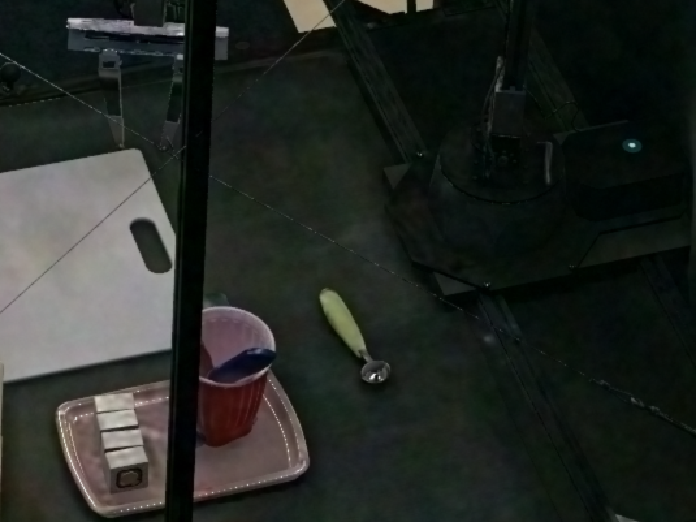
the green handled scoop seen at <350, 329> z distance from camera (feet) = 14
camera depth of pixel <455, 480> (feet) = 14
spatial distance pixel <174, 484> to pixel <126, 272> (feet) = 2
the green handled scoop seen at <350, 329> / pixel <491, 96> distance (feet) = 1
